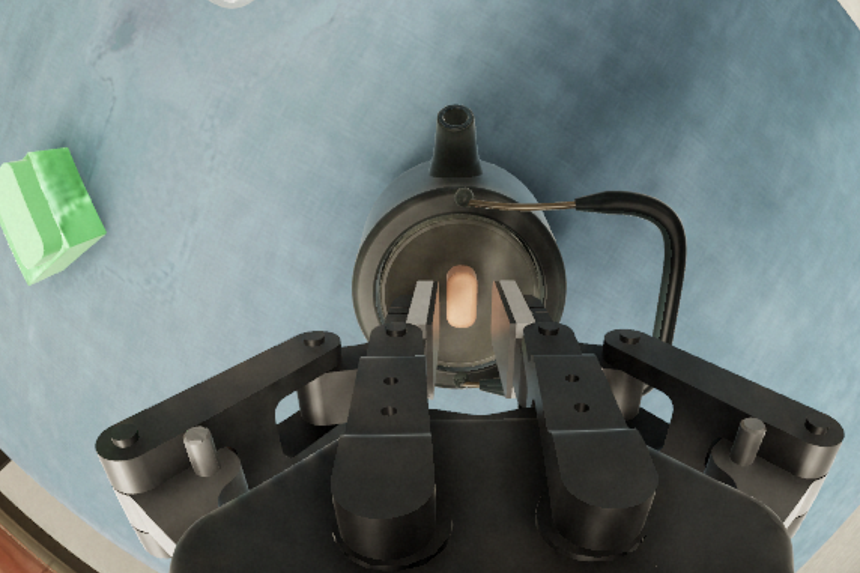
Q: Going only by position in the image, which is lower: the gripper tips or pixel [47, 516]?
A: In the image, pixel [47, 516] appears lower than the gripper tips.
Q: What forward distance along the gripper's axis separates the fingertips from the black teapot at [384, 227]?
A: The black teapot at [384, 227]: 0.020 m.
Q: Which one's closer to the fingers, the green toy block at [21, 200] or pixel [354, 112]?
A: The nearer one: pixel [354, 112].
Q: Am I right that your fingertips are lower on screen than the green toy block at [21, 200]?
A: Yes.
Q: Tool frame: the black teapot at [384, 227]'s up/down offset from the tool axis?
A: 0.024 m up in the wrist view.
